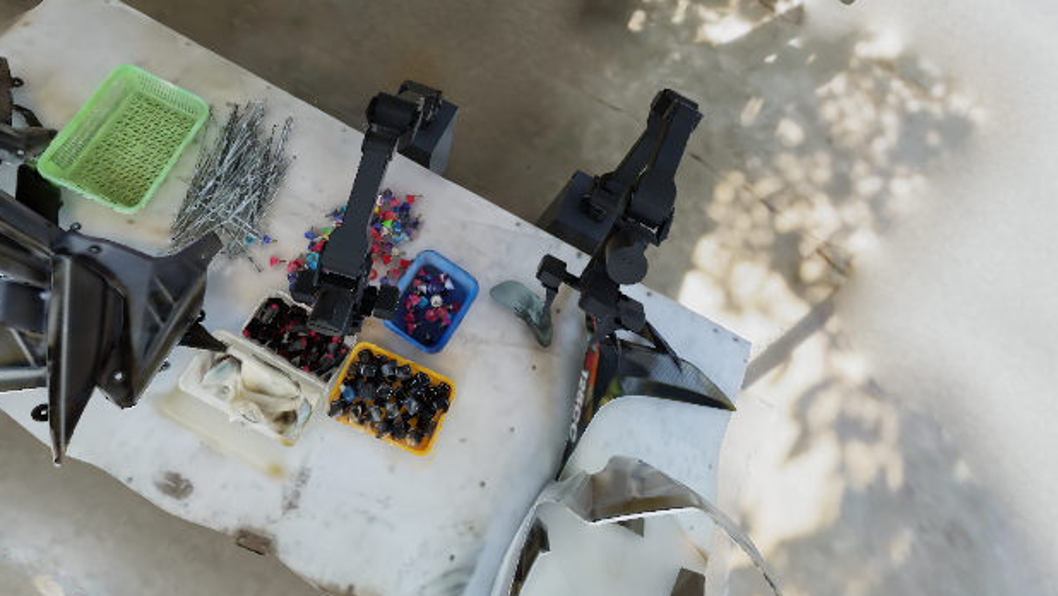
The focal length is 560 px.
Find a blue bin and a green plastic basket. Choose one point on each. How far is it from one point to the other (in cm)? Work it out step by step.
Blue bin: at (425, 257), depth ≈ 117.6 cm
Green plastic basket: at (130, 79), depth ≈ 114.7 cm
Difference across the image ≈ 69.7 cm
Depth difference = 117.6 - 114.7 = 2.9 cm
Total distance = sqrt(difference across the image^2 + depth difference^2) = sqrt(69.7^2 + 2.9^2) = 69.8 cm
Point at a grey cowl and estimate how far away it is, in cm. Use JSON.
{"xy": [627, 500], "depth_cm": 81.5}
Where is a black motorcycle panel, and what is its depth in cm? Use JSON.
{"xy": [149, 281], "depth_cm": 98.6}
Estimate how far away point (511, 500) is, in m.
1.10
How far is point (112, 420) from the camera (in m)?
1.01
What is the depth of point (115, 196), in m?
1.11
